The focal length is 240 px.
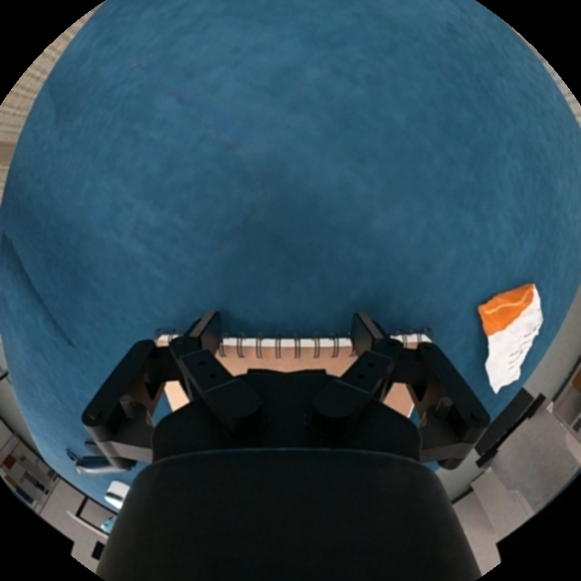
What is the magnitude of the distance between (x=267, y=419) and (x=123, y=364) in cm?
6.6

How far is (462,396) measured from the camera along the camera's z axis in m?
0.064

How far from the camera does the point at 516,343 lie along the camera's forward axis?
131 millimetres

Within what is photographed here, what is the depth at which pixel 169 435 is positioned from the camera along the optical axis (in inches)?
2.07

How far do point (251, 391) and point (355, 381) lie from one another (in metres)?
0.033

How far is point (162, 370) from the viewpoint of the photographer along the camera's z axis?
9.7 centimetres

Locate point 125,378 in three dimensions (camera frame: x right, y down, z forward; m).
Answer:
(-0.063, 0.034, 0.071)

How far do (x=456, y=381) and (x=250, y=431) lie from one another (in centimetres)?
7.7

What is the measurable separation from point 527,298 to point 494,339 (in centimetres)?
5.5

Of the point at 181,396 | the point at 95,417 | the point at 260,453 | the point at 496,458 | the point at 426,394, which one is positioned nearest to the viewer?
the point at 260,453

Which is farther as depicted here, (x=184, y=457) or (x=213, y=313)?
(x=213, y=313)

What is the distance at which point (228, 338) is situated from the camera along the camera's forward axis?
0.505 feet

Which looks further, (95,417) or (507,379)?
(507,379)

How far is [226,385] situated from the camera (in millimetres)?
66

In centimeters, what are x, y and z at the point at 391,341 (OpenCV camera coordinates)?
(4.8, 2.4, 10.3)

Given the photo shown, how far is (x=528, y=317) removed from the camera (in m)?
0.131

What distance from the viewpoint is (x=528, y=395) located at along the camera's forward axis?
0.229 metres
